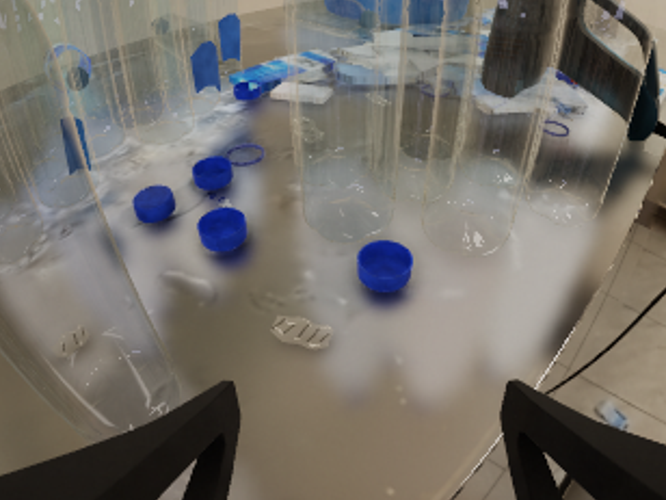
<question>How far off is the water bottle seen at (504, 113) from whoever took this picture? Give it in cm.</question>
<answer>The camera is 18.8 centimetres from the water bottle seen at (504, 113).</answer>
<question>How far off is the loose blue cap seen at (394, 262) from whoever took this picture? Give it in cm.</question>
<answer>The camera is 23.7 centimetres from the loose blue cap seen at (394, 262).</answer>
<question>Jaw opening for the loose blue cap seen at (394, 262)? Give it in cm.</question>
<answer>I'd say 3.0 centimetres.</answer>
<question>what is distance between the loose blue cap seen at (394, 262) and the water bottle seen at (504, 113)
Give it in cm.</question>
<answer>10.1 centimetres</answer>
